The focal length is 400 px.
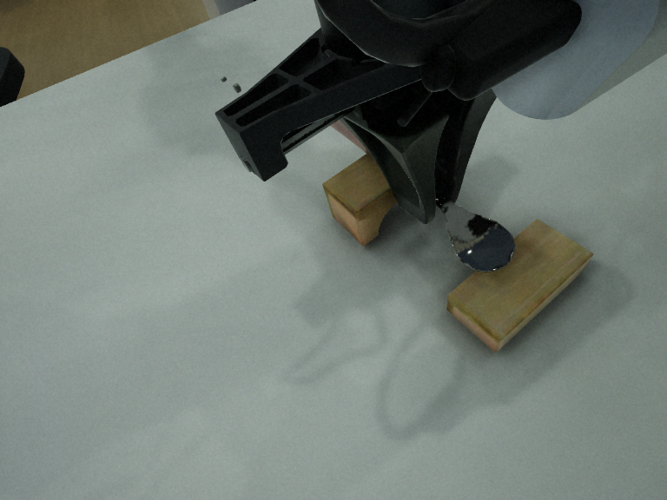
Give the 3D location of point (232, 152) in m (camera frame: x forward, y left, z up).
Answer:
(0.289, 0.074, 0.071)

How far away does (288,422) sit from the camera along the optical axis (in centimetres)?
17.4

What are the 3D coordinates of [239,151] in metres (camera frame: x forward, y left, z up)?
(0.130, 0.031, 0.032)

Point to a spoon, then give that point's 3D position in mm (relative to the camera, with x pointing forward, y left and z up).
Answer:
(476, 250), at (184, -66, 0)

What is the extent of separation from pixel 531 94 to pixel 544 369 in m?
0.13

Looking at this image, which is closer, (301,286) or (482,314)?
(482,314)

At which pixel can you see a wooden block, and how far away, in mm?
[493, 296], 172 mm

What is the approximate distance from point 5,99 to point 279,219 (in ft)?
4.14

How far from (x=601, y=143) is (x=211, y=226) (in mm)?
237

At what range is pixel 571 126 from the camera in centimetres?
24.0

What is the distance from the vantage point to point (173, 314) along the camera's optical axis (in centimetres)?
21.8

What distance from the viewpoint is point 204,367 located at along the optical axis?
0.20 metres

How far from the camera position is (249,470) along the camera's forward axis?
166 mm

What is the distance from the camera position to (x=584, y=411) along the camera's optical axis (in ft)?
0.51

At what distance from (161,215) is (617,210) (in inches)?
10.52

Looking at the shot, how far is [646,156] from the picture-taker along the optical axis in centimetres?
21.7

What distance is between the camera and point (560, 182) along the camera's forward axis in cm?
21.8

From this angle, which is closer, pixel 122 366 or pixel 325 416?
pixel 325 416

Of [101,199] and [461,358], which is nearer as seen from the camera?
[461,358]
